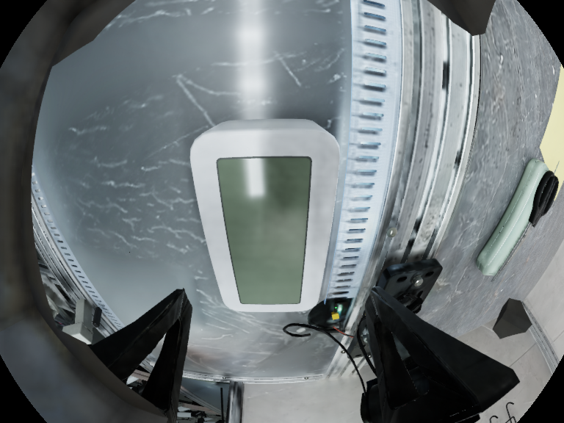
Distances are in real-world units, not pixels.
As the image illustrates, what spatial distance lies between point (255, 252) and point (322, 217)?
4.4cm

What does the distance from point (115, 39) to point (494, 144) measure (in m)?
0.348

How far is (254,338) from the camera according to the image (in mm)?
271

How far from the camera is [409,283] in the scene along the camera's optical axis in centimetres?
18.5

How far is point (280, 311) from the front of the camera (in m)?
0.159

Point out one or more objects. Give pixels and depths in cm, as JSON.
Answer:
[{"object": "pale green case", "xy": [521, 204], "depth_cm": 15.0}]

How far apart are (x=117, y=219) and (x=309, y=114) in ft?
0.632

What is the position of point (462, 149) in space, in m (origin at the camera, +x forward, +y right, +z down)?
(0.149, 0.169, -0.058)

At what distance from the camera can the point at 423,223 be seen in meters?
0.183

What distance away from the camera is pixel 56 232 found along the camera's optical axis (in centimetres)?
17.7

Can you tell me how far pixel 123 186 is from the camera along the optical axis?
15.1 cm

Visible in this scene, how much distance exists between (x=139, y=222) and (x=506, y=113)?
0.379m

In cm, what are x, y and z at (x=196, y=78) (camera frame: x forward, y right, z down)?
(11.6, -5.5, -8.6)

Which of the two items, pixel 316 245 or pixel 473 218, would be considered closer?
pixel 316 245

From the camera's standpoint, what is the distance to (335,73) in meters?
0.117

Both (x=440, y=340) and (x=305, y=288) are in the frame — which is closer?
(x=440, y=340)

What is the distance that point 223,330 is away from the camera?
0.261 metres

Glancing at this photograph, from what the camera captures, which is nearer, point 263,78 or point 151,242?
point 263,78
